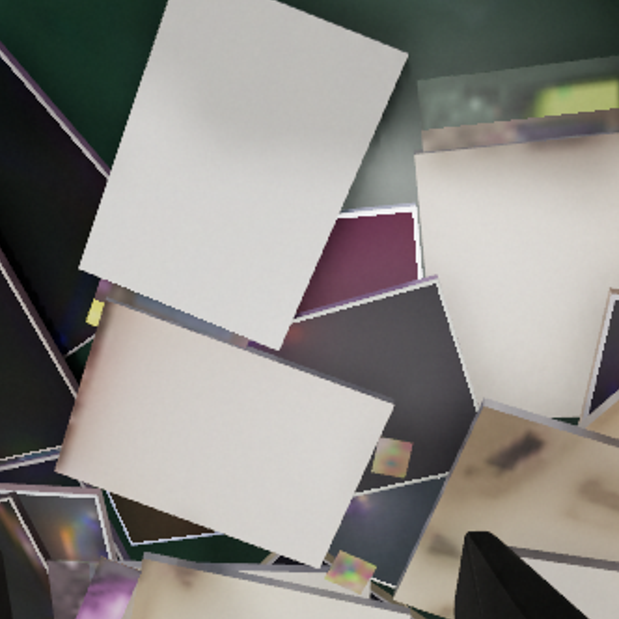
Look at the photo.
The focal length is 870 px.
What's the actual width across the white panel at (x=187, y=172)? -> 44 mm.
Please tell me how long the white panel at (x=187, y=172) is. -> 66 mm.
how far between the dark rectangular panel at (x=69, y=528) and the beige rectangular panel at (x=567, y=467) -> 116 mm.
